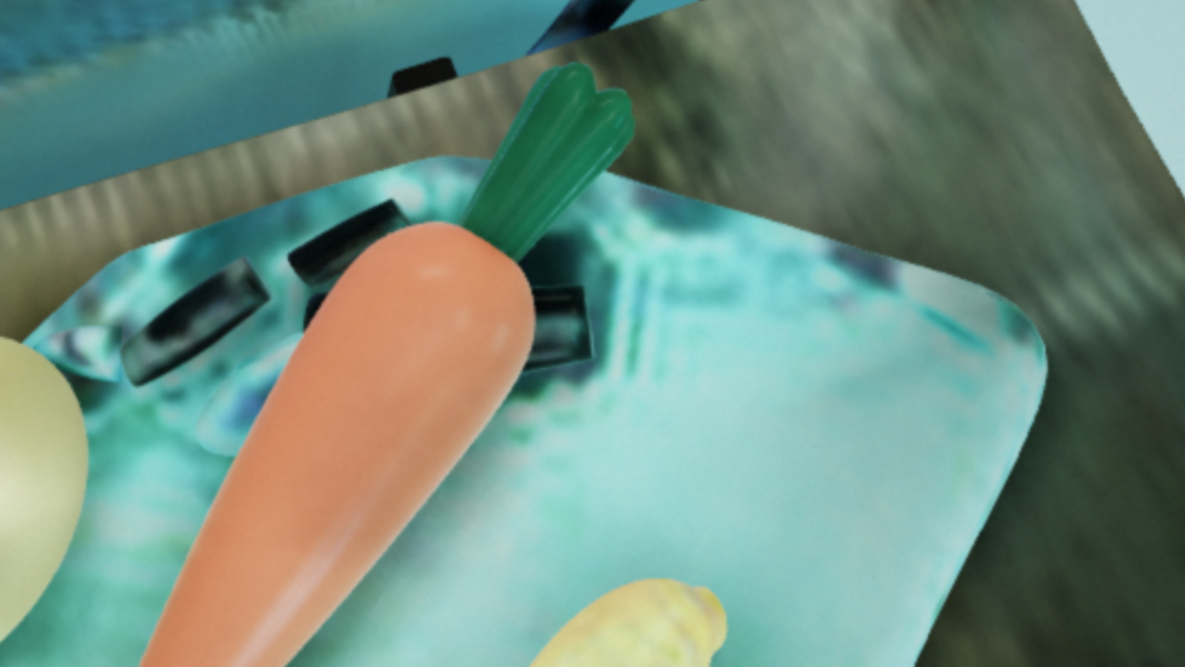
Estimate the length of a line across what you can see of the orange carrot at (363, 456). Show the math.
True size ~ 2.7 cm
Edges: (269, 394), (427, 499)
Size in pixels = sqrt((427 - 269)**2 + (499 - 394)**2) = 190 px
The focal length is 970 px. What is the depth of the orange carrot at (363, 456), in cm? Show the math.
Depth = focal length * true size / size in pixels = 970 * 2.7 / 190 = 13.8 cm
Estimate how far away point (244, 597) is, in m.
0.128
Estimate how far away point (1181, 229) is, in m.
0.187
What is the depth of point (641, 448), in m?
0.156
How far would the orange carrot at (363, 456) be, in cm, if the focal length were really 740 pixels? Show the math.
Depth = focal length * true size / size in pixels = 740 * 2.7 / 190 = 10.5 cm
